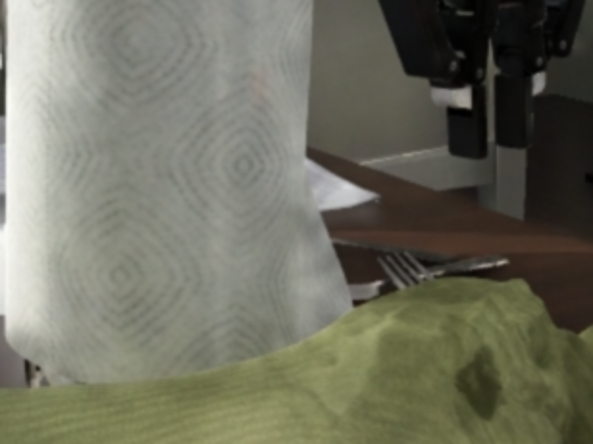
(1) Check the photo: how much farther is the spot at (443, 87) than the spot at (501, 391)?
Solution: 8.5 in.
(2) Check the photo: how much farther is the spot at (445, 166) than the spot at (318, 354)?
Solution: 80.1 in.
(3) Check the photo: how much farther is the spot at (489, 123) than the paper towel roll near (129, 116)?
Solution: 79.3 in.
(4) please estimate depth for the spot at (424, 225)
Solution: 42.2 in.
